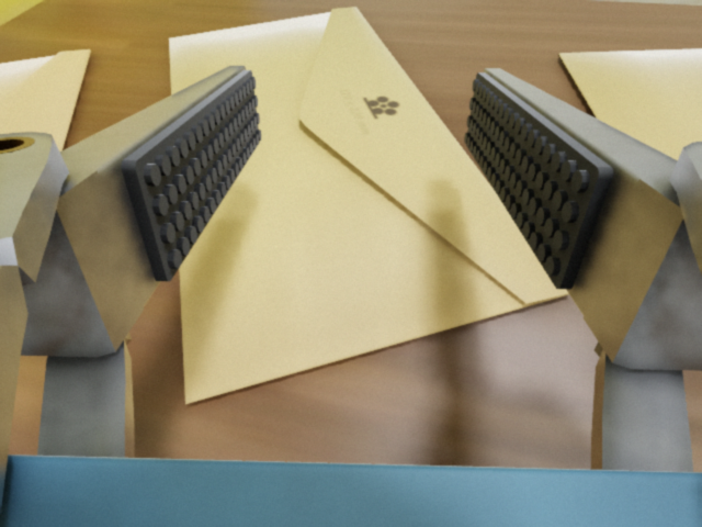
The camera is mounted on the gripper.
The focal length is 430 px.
Check whether the distance from the camera to the spot at <187, 139> exceeds 5.7 cm. Write 1 for yes and 0 for no.
1
Check which of the spot at <196, 504> and the spot at <365, 209> is farther from the camera.
The spot at <365, 209>.
At what distance from the camera does the spot at <472, 190> appear?
Approx. 14.6 cm.
Kindly provide the distance between the spot at <196, 504> and the spot at <472, 190>.
Approx. 14.0 cm.
